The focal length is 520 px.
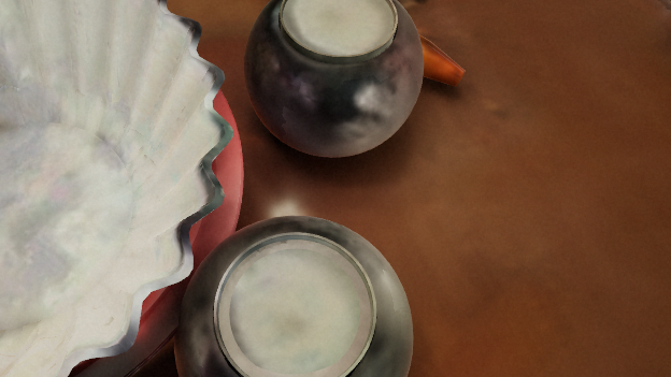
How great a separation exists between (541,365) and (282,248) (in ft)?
0.358

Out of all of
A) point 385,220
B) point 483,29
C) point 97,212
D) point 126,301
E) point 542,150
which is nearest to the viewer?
point 126,301

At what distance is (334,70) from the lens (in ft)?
0.563

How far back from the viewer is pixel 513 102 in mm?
241

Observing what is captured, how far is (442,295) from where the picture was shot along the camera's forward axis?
19.5 cm

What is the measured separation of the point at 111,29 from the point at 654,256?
0.221 metres

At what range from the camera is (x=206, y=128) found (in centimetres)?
14.5

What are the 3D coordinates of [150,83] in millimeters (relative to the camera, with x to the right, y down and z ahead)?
(-62, -35, 169)

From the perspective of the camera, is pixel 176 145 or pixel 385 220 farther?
pixel 385 220

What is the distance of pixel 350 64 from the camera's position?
0.567 feet

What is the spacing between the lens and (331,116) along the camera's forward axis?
179 mm

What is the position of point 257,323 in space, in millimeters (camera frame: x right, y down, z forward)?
(-20, 34, 130)

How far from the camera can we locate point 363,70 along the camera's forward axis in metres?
0.173

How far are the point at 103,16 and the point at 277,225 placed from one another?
0.098 m

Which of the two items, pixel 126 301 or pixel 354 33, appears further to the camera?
pixel 354 33

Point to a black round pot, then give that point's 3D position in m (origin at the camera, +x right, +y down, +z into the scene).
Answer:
(286, 78), at (-0.017, -0.037, 0.175)

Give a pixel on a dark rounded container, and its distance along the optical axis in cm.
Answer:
[288, 298], 13.3 cm

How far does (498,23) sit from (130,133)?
7.38 inches

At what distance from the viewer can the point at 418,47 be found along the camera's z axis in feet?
0.620
